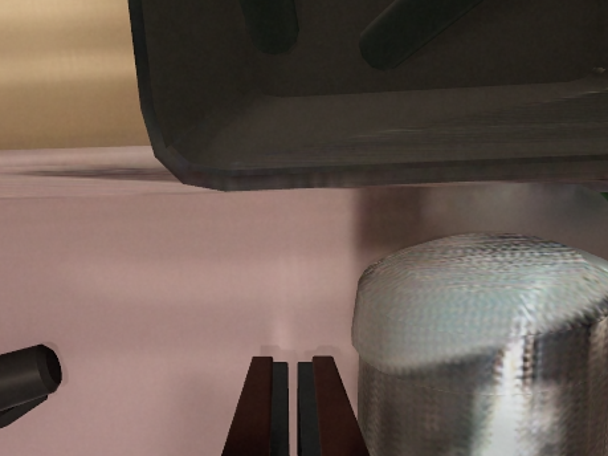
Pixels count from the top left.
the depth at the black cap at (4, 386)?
Approx. 7.0 in.
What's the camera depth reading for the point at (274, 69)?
Approx. 7.0 in.
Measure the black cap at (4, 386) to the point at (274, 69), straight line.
Approx. 3.4 in.
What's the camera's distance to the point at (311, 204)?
Approx. 7.2 in.
